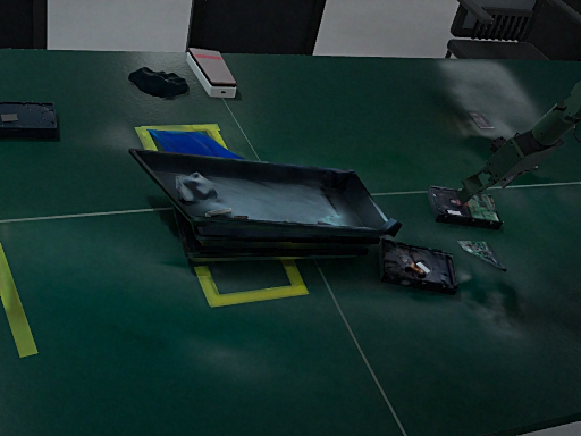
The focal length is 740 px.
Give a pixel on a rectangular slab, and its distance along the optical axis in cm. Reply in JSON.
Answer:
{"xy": [204, 59], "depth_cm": 184.1}

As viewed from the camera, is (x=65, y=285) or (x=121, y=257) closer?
(x=65, y=285)

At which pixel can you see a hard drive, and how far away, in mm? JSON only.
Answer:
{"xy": [482, 215], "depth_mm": 1587}

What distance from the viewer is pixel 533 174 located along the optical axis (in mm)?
1819

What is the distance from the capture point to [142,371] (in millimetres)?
1112

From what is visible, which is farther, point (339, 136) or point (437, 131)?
point (437, 131)

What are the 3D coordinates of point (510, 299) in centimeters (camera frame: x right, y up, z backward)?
(42.6, -15.7, -142.6)

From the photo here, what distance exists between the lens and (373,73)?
2.07 m

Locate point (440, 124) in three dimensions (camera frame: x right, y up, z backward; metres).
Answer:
(0.392, 0.244, -1.919)

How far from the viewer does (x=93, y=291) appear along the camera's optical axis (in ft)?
4.00

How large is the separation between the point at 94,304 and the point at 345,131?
2.710 ft

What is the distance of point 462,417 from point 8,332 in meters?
0.72

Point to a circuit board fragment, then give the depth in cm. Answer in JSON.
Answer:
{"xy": [481, 248], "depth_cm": 152.5}

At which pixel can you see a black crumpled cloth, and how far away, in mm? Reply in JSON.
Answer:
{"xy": [166, 87], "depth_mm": 1741}

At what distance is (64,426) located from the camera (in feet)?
3.33

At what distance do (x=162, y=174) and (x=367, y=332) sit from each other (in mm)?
484

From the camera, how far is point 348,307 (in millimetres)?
1315

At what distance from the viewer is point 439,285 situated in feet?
4.53

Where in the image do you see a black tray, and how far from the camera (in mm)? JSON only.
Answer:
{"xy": [253, 178], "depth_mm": 1442}

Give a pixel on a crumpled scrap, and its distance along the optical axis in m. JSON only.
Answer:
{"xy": [195, 192], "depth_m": 1.339}

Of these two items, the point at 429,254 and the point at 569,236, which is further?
the point at 569,236

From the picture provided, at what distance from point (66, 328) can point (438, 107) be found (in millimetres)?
1225

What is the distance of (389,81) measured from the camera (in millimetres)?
2052
